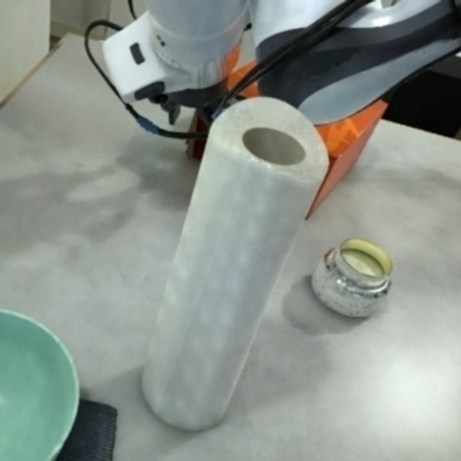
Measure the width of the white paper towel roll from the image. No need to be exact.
0.07 meters.
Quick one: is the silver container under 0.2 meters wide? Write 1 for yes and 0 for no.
1
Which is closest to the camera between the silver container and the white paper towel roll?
The white paper towel roll.
